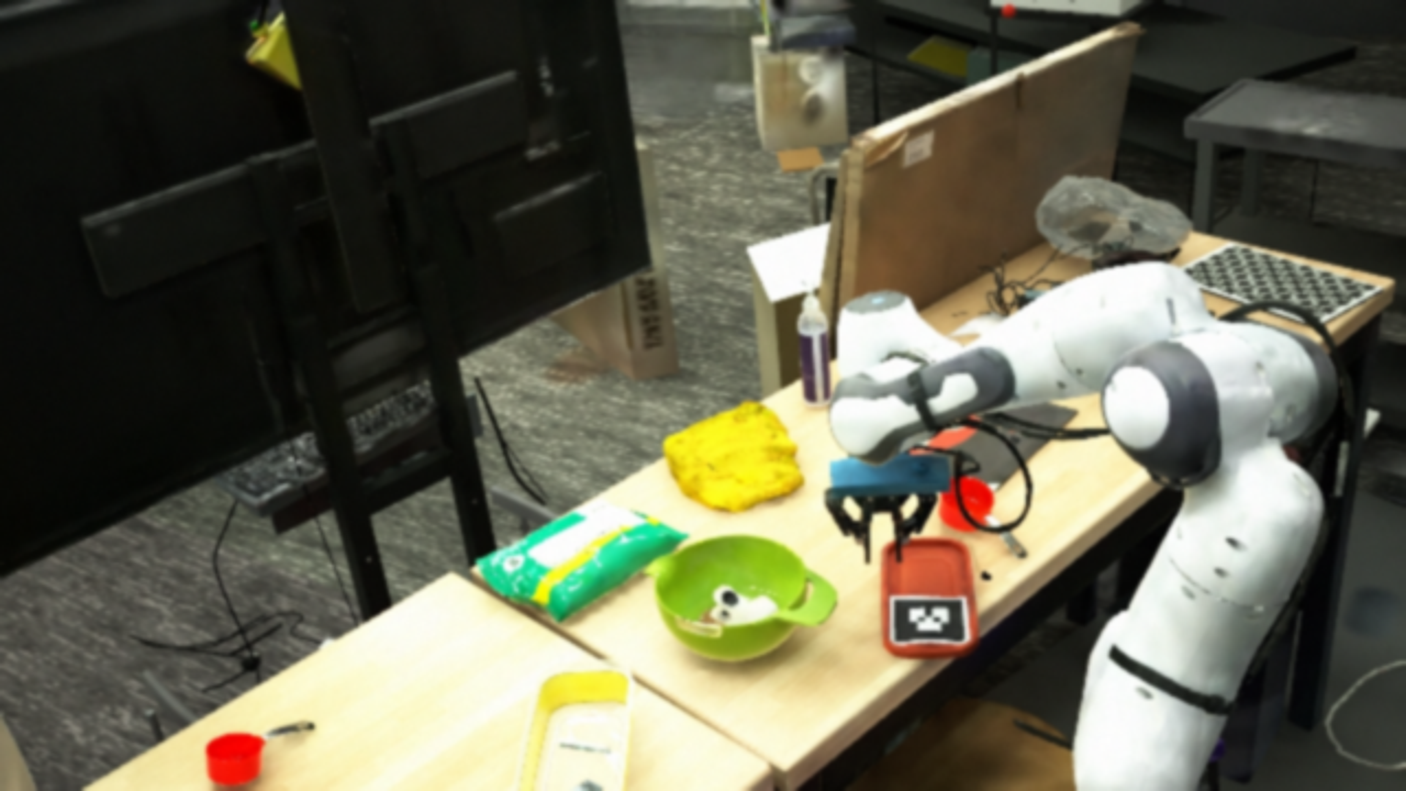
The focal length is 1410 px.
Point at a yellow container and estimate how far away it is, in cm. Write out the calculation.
Pixel: (556, 712)
Edge pixels: (525, 723), (632, 728)
Size in pixels = √((632 − 525)² + (728 − 723)²) = 107 px
Real size ≈ 12.0 cm
Depth = focal length × real size ÷ size in pixels = 1410 × 12.0 ÷ 107 = 158.1 cm
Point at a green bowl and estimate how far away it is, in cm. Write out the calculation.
Pixel: (723, 556)
Edge pixels: (665, 625), (805, 564)
Size in pixels = √((805 − 665)² + (625 − 564)²) = 153 px
Real size ≈ 19.0 cm
Depth = focal length × real size ÷ size in pixels = 1410 × 19.0 ÷ 153 = 175.1 cm
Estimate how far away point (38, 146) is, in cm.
217.1
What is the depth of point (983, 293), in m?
2.537
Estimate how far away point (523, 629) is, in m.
1.811
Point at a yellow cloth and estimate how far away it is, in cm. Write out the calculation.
Pixel: (741, 480)
Edge pixels: (679, 486), (789, 439)
Size in pixels = √((789 − 679)² + (486 − 439)²) = 120 px
Real size ≈ 18.0 cm
Depth = focal length × real size ÷ size in pixels = 1410 × 18.0 ÷ 120 = 211.5 cm
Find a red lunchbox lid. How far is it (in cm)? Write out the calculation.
Pixel: (921, 605)
Edge pixels: (881, 597), (974, 597)
Size in pixels = 974 − 881 = 93 px
Real size ≈ 11.6 cm
Depth = focal length × real size ÷ size in pixels = 1410 × 11.6 ÷ 93 = 175.9 cm
